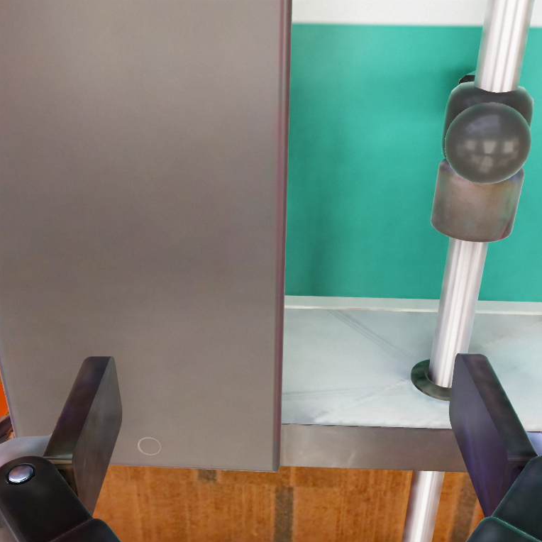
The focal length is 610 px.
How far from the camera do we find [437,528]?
1486mm

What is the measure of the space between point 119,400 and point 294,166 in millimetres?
194

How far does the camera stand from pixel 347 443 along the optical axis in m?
0.268

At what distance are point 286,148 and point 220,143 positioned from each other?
22 millimetres

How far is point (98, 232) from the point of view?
0.723 feet

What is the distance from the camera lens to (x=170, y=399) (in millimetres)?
254

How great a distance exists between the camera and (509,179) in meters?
0.230

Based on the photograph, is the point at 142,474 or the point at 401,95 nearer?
the point at 401,95

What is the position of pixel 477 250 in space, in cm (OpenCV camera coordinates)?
(8.5, -0.8, 25.2)

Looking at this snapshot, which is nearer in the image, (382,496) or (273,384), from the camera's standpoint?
(273,384)

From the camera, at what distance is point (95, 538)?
9.6 centimetres

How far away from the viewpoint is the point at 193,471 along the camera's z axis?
1422 millimetres

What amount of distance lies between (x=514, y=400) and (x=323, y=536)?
1366 mm

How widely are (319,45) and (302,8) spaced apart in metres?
0.018

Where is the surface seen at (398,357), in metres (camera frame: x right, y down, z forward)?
(0.064, 0.043, 0.309)

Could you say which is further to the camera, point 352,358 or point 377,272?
point 377,272

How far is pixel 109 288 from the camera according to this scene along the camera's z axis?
0.231m
